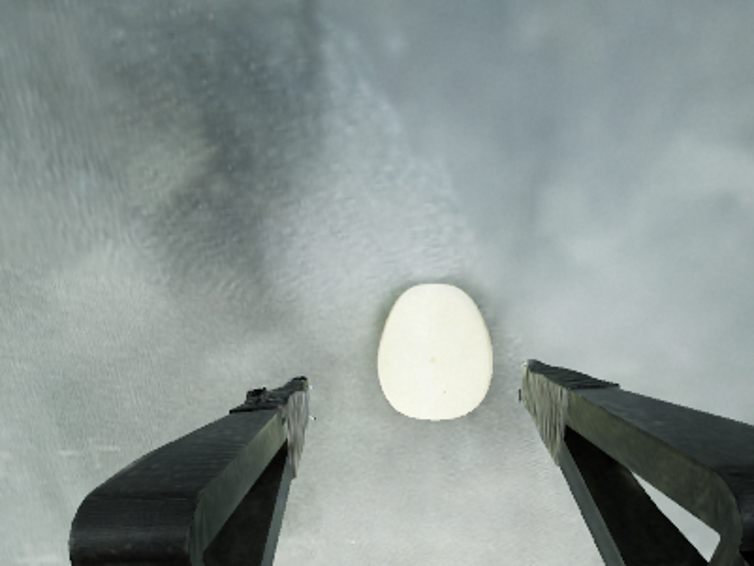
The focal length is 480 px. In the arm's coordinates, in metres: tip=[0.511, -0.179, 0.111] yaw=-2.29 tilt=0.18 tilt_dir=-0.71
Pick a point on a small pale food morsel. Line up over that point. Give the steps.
Small pale food morsel: pixel (425, 343)
Where the gripper would land: (409, 365)
Gap right in the image: about 0.005 m
Gap up in the image: about 0.007 m
Image right, in the arm's axes = (cos(yaw), sin(yaw)) = (cos(-2.29), sin(-2.29)) = (-0.659, -0.752)
Image up, in the arm's axes = (-sin(yaw), cos(yaw)) = (0.752, -0.659)
Move = gap right * image right + gap up * image up = 0.005 * (-0.659, -0.752) + 0.007 * (0.752, -0.659) = (0.002, -0.008) m
Goal = tip + move = (0.511, -0.179) + (0.002, -0.008) = (0.513, -0.187) m
Distance to move = sqrt(0.002^2 + (-0.008)^2) = 0.008 m
Lined up already (within 0.02 m)? 0.008 < 0.02, so yes
